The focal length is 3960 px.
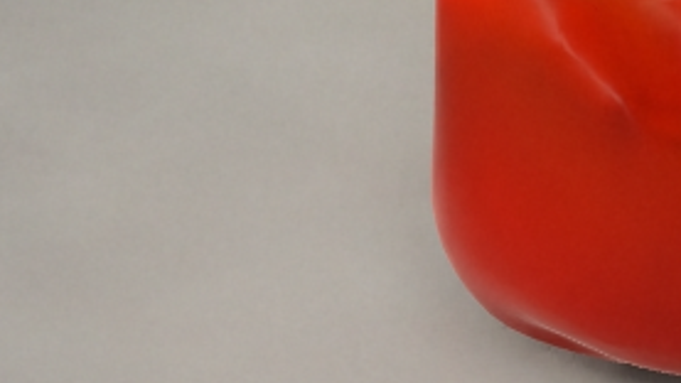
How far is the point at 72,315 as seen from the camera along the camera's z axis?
0.451 meters

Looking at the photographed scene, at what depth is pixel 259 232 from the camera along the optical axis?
0.463 m

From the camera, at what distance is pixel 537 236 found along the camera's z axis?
420mm

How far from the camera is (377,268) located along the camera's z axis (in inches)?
17.94

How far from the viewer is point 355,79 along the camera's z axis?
487 mm

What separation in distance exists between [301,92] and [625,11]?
3.12 inches

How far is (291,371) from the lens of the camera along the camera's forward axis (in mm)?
441

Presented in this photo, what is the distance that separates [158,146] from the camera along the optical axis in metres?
0.478

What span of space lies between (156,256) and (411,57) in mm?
49

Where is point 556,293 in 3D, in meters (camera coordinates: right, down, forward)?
(0.023, 0.011, 0.422)

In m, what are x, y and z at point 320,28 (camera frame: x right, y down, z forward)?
(-0.002, -0.021, 0.497)

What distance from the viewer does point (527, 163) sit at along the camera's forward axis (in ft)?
1.374

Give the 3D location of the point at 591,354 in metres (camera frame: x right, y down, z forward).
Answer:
(0.028, 0.018, 0.439)

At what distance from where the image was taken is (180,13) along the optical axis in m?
0.501

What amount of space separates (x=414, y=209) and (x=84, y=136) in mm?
44
